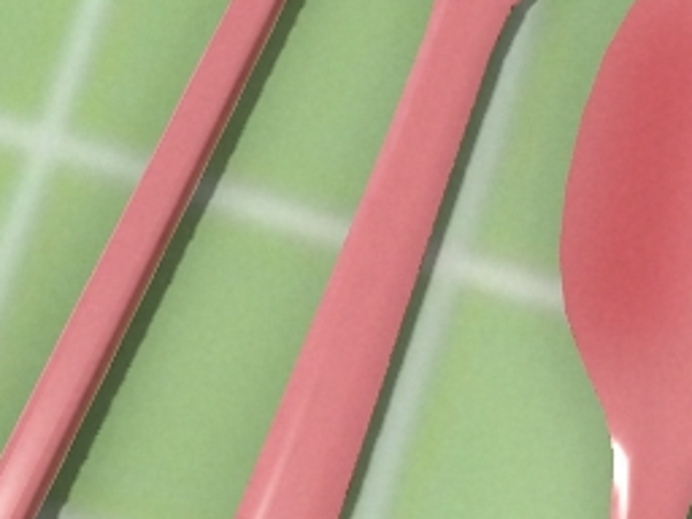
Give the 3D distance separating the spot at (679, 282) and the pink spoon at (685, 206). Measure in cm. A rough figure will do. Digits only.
1
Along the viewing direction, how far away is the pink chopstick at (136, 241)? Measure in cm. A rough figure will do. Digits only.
17
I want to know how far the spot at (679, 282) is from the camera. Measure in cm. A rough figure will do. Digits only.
17
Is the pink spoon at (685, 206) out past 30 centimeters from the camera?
no
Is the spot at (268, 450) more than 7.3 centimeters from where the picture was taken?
yes
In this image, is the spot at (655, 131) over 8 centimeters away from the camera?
yes
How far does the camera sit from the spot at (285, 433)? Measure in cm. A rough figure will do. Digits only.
17
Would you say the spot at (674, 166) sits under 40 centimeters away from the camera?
yes
